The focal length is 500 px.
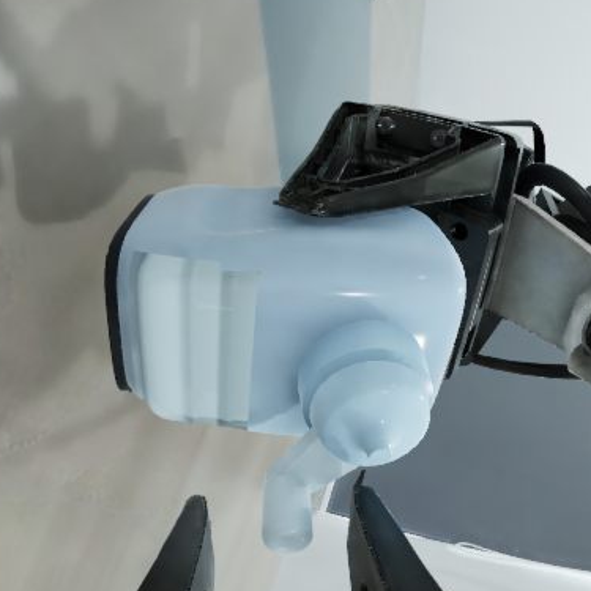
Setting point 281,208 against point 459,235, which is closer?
point 281,208

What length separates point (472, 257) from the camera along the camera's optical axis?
175mm

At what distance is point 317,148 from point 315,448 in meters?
0.092

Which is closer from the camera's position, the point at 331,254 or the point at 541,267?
the point at 331,254

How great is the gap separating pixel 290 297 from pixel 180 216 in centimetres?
4.0

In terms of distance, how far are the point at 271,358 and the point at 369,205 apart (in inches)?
1.91

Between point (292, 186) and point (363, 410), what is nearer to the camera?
point (363, 410)

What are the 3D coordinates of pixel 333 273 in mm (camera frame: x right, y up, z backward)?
(8, 5, -106)

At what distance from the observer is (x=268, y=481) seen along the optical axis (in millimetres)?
104

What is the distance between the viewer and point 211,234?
0.116 m

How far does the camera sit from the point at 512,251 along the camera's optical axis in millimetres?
188

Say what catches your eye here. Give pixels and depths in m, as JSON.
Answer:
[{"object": "light blue container", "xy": [363, 356], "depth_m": 0.099}]

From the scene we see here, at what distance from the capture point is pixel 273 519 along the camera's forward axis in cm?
9.4

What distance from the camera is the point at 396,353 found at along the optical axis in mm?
99

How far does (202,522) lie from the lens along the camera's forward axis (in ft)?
0.277

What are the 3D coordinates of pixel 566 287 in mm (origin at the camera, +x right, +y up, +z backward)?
(99, 5, -164)

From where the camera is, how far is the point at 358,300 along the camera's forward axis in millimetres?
106

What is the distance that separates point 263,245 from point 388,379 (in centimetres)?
4.0
